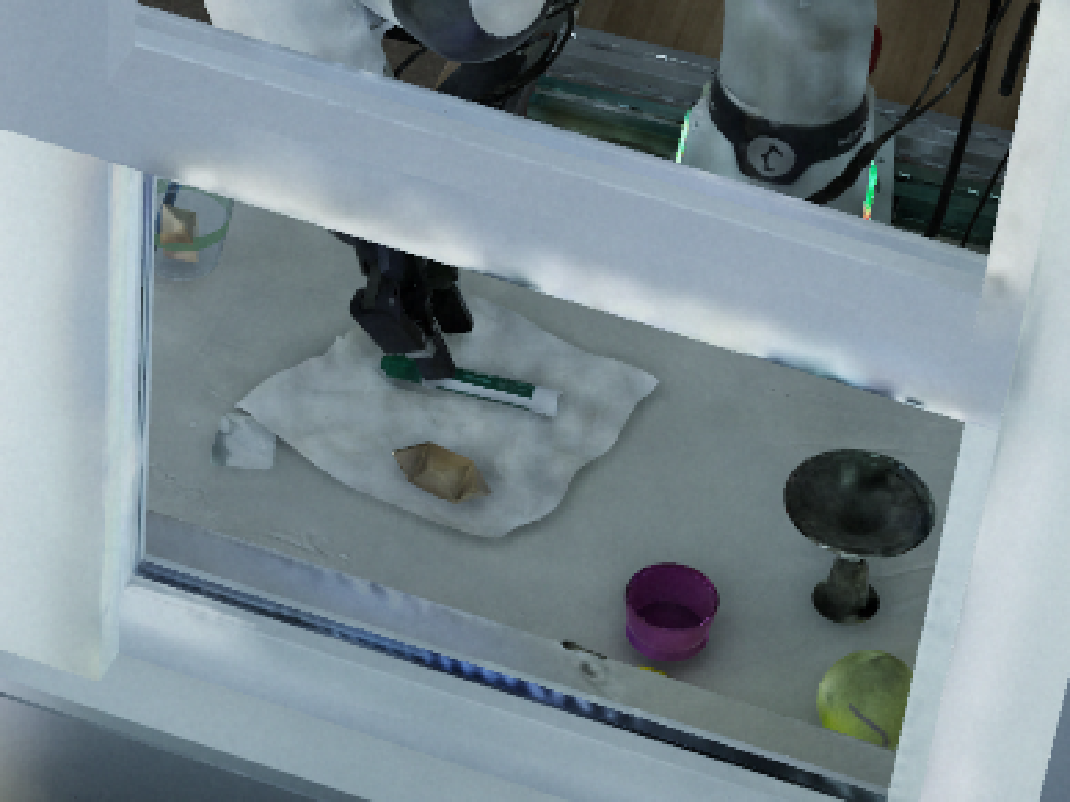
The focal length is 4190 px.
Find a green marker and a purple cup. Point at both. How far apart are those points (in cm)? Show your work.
Green marker: at (489, 389), depth ≈ 274.7 cm
Purple cup: at (682, 624), depth ≈ 262.2 cm
Difference across the image ≈ 19.2 cm
Depth difference = 274.7 - 262.2 = 12.5 cm
Straight-line distance = sqrt(difference across the image^2 + depth difference^2) = sqrt(19.2^2 + 12.5^2) = 22.9 cm
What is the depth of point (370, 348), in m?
2.774
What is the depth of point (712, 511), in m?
2.707
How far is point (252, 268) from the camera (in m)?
2.834
